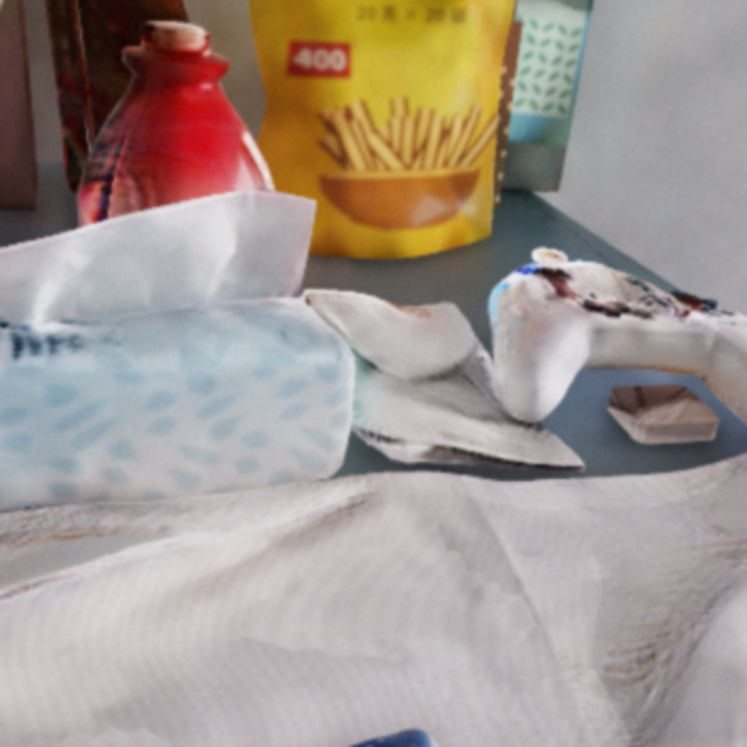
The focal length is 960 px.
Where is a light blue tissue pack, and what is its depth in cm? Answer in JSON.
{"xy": [89, 364], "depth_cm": 33.9}
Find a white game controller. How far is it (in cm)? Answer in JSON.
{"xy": [564, 296], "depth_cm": 50.0}
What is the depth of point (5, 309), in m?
0.344
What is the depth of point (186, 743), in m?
0.265
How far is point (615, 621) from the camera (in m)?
0.332
